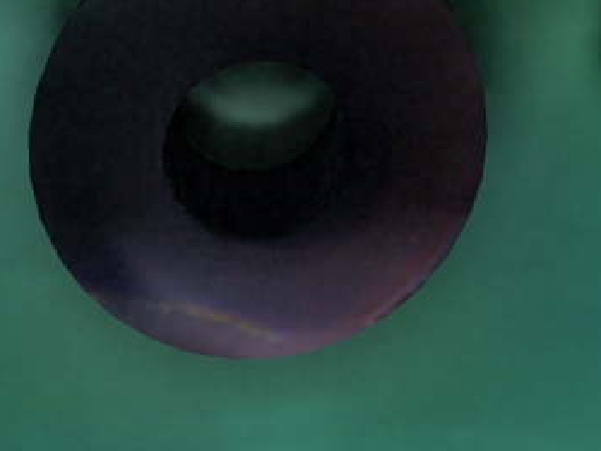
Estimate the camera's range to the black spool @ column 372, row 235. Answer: 3.5 in.
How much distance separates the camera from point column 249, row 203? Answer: 3.7 in.
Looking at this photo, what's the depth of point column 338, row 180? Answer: 3.5 in.
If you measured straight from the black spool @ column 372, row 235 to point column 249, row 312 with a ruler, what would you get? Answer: 0.4 in.
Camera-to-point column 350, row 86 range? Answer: 3.2 in.
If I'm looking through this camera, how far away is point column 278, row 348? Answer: 3.6 in.
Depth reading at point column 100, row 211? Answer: 3.3 in.
